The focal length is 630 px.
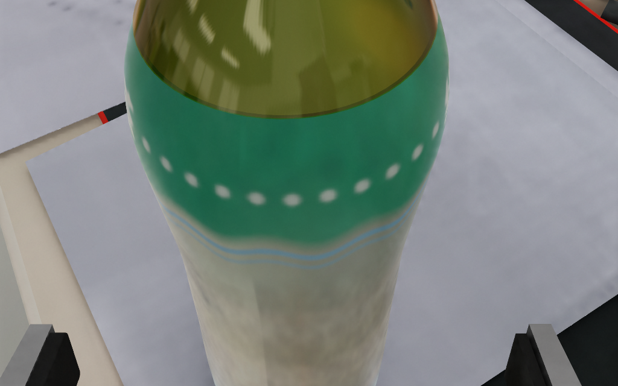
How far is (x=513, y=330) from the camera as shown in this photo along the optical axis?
25.0 cm

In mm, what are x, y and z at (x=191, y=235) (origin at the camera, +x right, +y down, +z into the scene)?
(-22, 8, 117)

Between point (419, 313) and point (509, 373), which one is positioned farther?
point (419, 313)

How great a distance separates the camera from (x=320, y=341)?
14.7 centimetres

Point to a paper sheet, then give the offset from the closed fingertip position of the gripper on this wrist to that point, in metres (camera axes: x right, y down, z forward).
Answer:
(536,23), offset (0.135, -0.128, 0.243)

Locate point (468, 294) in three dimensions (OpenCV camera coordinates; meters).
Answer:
(0.066, 0.042, 0.260)

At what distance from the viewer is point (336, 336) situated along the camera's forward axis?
0.148 m

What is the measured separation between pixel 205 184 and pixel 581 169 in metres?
0.247

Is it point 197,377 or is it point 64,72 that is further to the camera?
point 64,72

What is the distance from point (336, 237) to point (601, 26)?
0.320 meters

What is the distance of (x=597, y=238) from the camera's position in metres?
0.276

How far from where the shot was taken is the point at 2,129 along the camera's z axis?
31.6cm

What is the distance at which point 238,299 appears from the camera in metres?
0.132

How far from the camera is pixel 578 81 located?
1.094ft

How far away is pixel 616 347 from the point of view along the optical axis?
24.9cm

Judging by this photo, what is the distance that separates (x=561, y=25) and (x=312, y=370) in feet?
0.945

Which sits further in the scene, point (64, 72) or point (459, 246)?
point (64, 72)

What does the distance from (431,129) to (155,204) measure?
20.4cm
